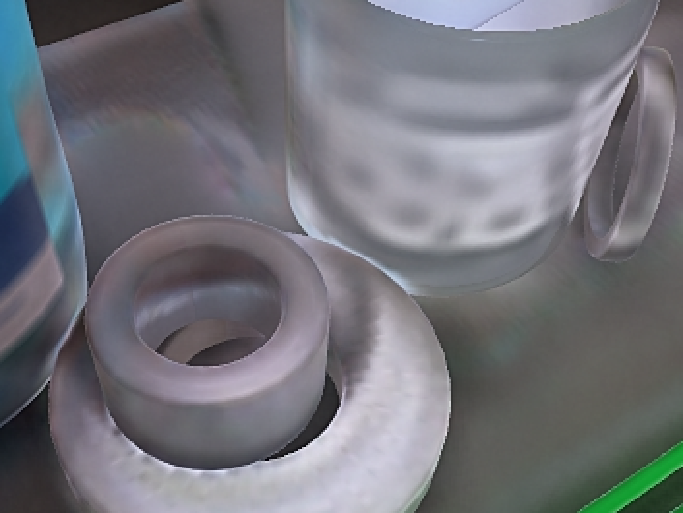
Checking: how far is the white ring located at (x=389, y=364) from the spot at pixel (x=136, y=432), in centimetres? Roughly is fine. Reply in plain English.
Around 7 centimetres.
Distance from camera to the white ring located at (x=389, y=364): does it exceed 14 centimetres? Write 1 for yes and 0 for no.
1
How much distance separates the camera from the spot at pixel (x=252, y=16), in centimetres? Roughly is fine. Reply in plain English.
Its depth is about 35 centimetres.
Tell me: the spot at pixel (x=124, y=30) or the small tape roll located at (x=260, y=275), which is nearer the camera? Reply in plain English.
The small tape roll located at (x=260, y=275) sits closer.
